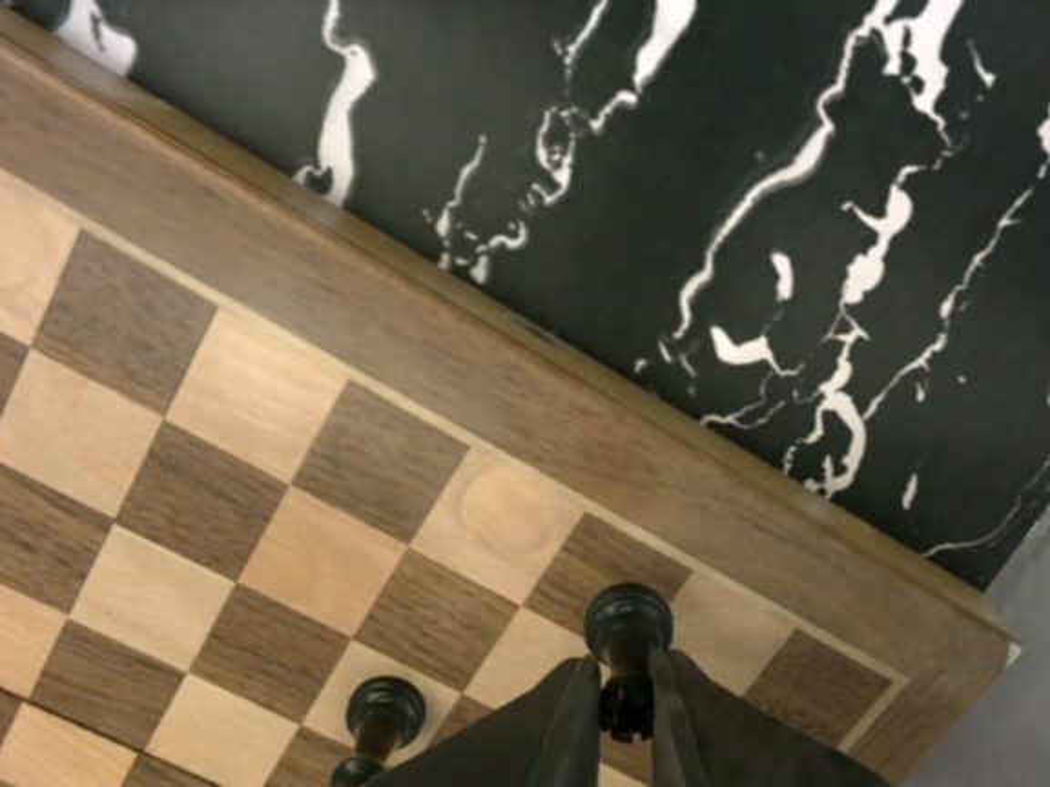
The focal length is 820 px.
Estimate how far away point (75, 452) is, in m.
0.184
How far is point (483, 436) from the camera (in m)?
0.184
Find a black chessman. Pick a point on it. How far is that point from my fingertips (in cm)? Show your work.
Where the fingertips would meet: pixel (630, 734), depth ≈ 15.0 cm
Black chessman: pixel (633, 625), depth ≈ 15.4 cm
Ahead = object depth − fingertip depth = 15.4 − 15.0 = 0.4 cm
Right of the fingertips ≈ 0.1 cm
Down from the fingertips ≈ -1.8 cm
Distance = √(ahead² + right² + down²) = √(0.4² + 0.1² + (-1.8)²) = 1.8 cm
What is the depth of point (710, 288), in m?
0.199
